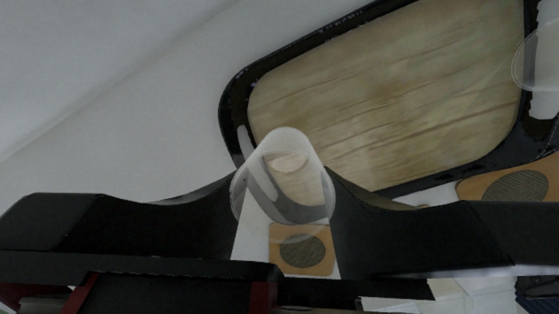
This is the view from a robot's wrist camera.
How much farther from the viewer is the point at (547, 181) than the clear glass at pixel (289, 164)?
5.6cm
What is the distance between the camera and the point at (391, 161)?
28.2cm
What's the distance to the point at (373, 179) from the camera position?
29.5cm
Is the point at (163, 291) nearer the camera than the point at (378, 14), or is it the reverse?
the point at (163, 291)
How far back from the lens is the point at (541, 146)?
23.0cm
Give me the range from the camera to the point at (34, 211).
3.5cm
